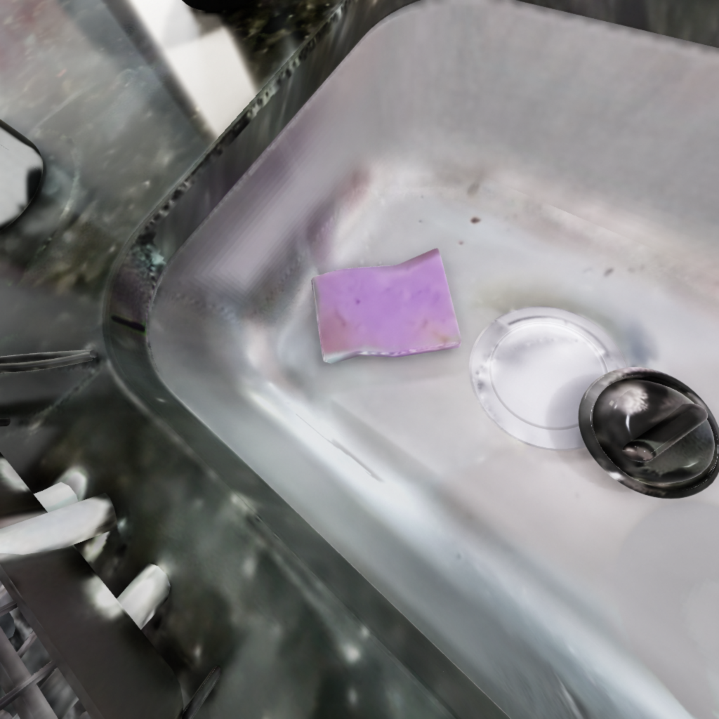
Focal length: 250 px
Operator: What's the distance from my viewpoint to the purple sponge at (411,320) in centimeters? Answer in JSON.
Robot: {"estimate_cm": 19.4}
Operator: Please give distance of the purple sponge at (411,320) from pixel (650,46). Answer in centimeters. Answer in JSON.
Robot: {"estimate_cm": 18.2}
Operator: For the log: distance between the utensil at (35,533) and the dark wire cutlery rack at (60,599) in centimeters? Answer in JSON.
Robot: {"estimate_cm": 1.9}
